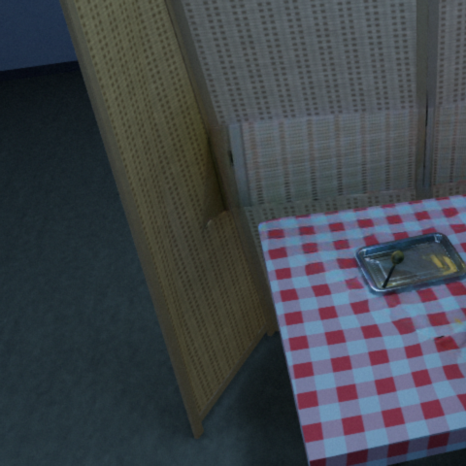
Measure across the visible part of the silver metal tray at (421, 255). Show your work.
True size ≈ 25.6 cm
Opposite edges: (362, 271), (457, 251)
Size in the image = sqrt((457 - 362)^2 + (271 - 251)^2) = 97 px
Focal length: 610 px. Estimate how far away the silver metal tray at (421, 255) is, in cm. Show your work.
Depth = focal length * true size / size in the image = 610 * 25.6 / 97 = 161.0 cm
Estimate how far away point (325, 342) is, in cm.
138.6
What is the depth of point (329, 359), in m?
1.343
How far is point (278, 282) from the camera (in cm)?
156.7
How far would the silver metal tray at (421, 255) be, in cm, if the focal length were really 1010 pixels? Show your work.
Depth = focal length * true size / size in the image = 1010 * 25.6 / 97 = 266.6 cm
